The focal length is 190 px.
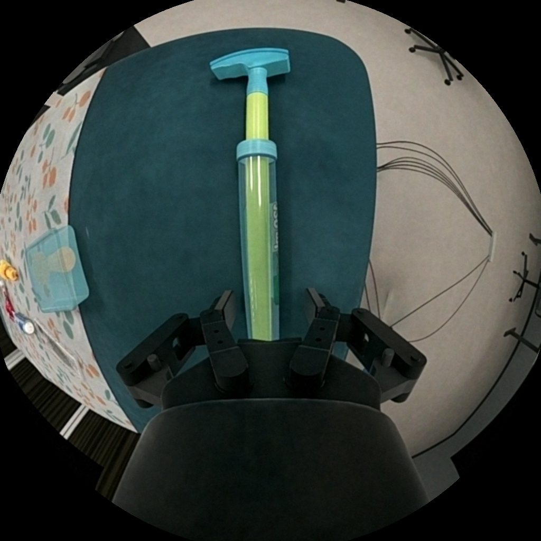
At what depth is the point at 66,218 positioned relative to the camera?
5.72 inches

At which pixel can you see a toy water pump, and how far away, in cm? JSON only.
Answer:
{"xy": [260, 65], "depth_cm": 9.4}

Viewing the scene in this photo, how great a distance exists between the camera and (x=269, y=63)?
9.3 centimetres

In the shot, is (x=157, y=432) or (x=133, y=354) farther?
(x=133, y=354)

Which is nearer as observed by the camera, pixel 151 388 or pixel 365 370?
pixel 151 388

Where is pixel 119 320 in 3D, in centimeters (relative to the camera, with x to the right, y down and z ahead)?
(-18.6, 6.2, 18.2)

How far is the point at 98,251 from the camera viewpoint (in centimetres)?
16.0

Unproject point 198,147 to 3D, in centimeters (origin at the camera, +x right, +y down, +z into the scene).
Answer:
(-6.3, -10.8, 13.9)

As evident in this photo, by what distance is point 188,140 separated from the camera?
0.447 feet

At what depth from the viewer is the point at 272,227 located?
13.3 centimetres

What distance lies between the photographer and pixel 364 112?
0.420 feet

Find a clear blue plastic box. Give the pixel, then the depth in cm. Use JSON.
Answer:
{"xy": [77, 283], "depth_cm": 14.9}

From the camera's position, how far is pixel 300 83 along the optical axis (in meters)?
0.121

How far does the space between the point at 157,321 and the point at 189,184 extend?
145 mm

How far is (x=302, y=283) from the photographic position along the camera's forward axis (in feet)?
0.561

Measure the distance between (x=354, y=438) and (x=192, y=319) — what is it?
4.42 inches

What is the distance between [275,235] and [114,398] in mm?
417

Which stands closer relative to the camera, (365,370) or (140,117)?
(140,117)

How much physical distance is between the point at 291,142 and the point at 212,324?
151mm
